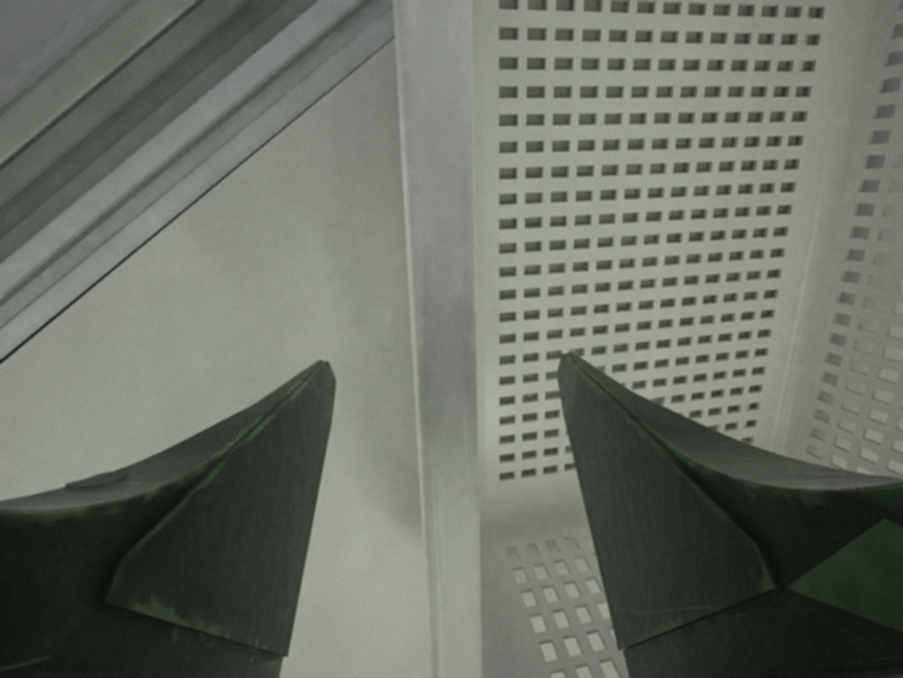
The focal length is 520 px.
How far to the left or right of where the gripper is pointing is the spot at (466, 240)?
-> right: 7 mm
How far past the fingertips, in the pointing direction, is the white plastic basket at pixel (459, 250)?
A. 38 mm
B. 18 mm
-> B. 18 mm
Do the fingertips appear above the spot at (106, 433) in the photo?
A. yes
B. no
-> A. yes
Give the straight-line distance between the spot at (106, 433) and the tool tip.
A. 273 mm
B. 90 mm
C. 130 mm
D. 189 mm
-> D. 189 mm
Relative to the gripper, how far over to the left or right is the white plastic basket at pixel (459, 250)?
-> right: 5 mm
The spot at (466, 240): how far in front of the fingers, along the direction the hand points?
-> 20 mm
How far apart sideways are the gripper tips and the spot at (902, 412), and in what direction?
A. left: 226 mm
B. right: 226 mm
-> B. right: 226 mm
